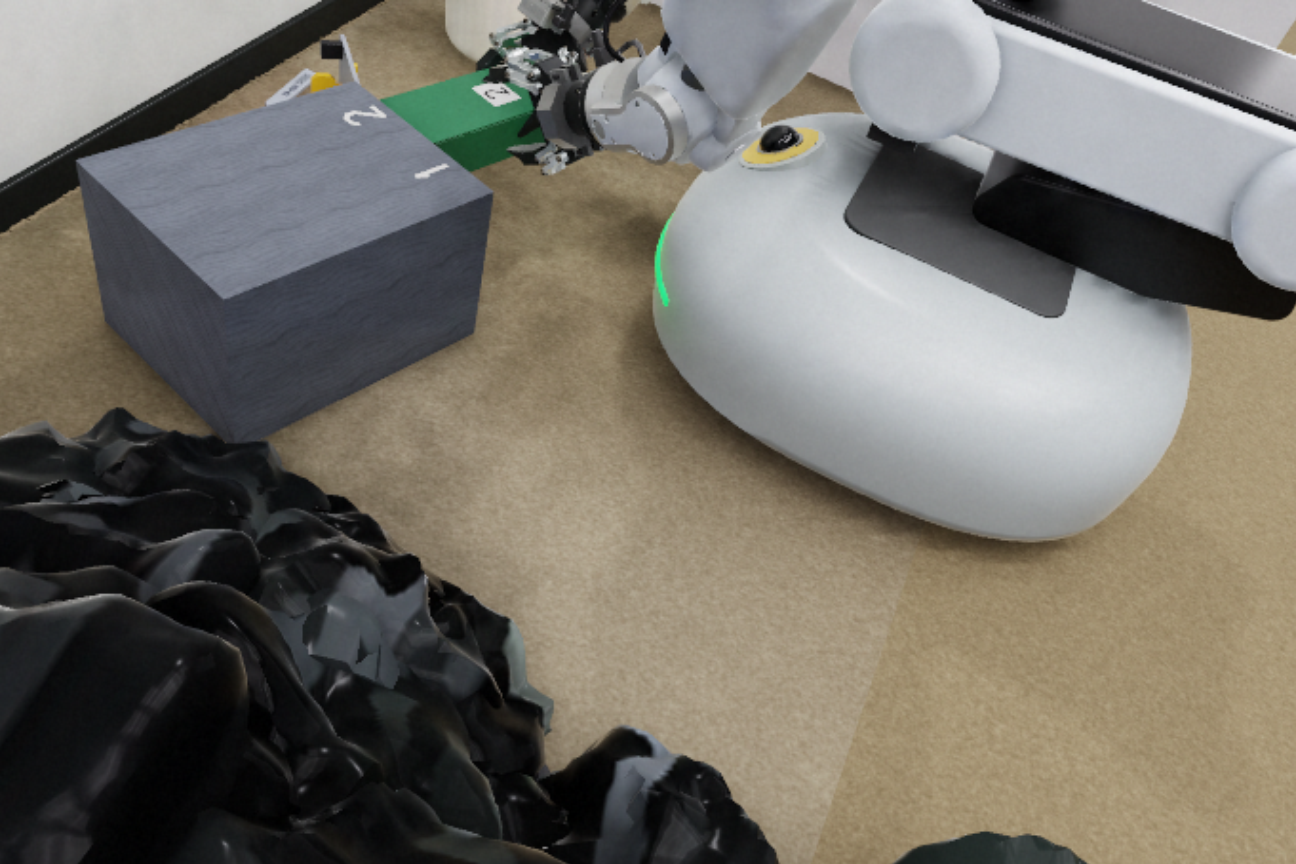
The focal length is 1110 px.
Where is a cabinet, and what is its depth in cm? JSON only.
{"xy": [214, 263], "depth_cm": 93.8}
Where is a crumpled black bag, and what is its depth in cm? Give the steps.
Pixel: (122, 450)
Edges: (80, 435), (330, 508)
Span in the image = sqrt((330 - 80)^2 + (508 - 435)^2) = 260 px
Physical span: about 21.9 cm
Distance = focal length * physical span / span in the image = 1110 * 21.9 / 260 = 93.5 cm
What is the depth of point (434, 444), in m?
1.12
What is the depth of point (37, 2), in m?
1.08
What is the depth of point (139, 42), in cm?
123.4
